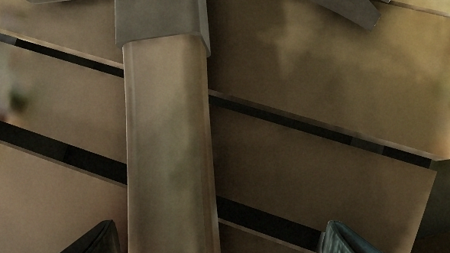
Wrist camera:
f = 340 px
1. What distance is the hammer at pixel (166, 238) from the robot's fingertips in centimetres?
That's about 2.1 cm.
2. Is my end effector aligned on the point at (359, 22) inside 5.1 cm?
no
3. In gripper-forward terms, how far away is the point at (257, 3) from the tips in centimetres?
Around 8.3 cm to go.
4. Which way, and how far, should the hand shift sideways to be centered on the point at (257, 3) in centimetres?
I'd say 1.6 cm to the right.
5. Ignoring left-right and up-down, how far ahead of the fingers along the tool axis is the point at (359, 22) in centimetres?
About 6.8 cm along the axis.
